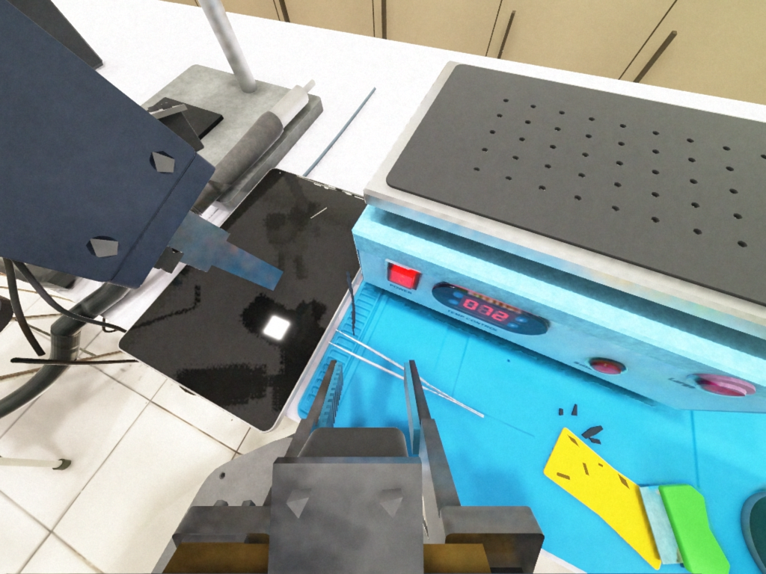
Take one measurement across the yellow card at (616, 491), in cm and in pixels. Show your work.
Real size ~ 3.3 cm
Endpoints: (597, 514), (628, 478)
Apparent size = sqrt((628 - 597)**2 + (514 - 478)**2) = 48 px
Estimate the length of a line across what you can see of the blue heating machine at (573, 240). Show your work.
Real size ~ 18.6 cm
Endpoints: (551, 357), (603, 90)
Apparent size = sqrt((603 - 551)**2 + (357 - 90)**2) = 272 px
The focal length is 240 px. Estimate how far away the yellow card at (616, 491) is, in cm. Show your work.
Distance from the camera = focal length * real size / apparent size = 240 * 3.3 / 48 = 16.5 cm
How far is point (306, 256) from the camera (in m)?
0.243
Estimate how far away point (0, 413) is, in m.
0.239
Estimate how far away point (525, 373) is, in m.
0.197
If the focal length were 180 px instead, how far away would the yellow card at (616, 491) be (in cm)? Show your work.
Distance from the camera = focal length * real size / apparent size = 180 * 3.3 / 48 = 12.4 cm
